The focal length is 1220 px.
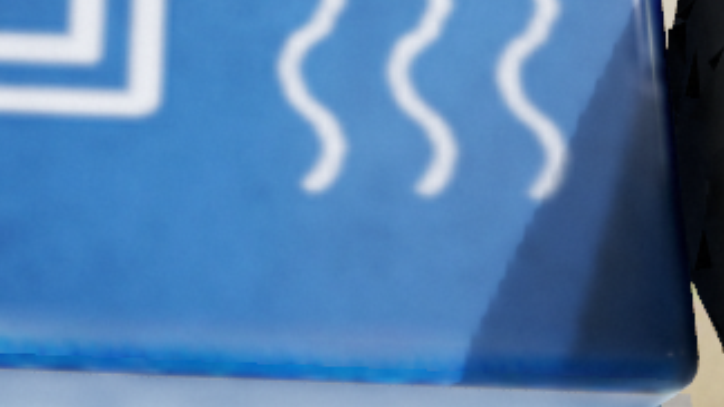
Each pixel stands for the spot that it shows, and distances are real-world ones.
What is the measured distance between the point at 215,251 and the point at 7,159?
15mm

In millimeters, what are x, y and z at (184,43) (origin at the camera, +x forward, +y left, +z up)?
(81, 12, 11)

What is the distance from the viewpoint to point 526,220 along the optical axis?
0.079 m

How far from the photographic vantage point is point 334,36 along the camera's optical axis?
82 millimetres

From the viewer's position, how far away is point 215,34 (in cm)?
8.2

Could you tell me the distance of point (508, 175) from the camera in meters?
0.080

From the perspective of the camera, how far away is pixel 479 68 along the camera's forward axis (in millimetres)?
82

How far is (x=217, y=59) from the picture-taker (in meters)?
0.081

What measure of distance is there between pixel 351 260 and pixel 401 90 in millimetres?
12

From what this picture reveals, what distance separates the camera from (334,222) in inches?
3.08

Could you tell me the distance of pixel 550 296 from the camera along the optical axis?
7.8cm

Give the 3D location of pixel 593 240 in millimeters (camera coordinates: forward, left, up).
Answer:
(79, -15, -2)

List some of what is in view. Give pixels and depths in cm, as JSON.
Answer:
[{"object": "blue pack", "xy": [101, 119], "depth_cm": 7.9}]

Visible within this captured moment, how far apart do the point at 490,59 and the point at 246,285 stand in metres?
0.022
